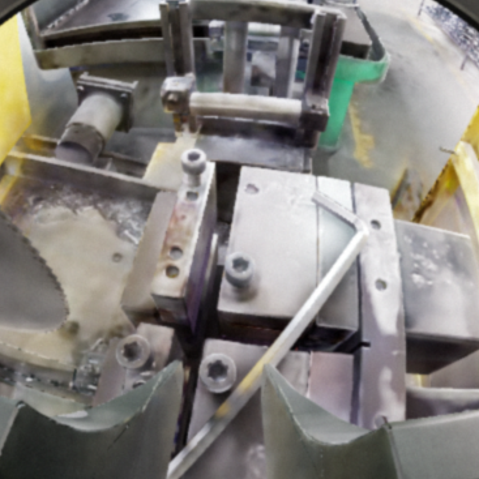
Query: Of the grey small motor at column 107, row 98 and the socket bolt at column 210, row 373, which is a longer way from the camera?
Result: grey small motor
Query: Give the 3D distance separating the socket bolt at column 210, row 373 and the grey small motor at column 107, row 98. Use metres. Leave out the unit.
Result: 0.87
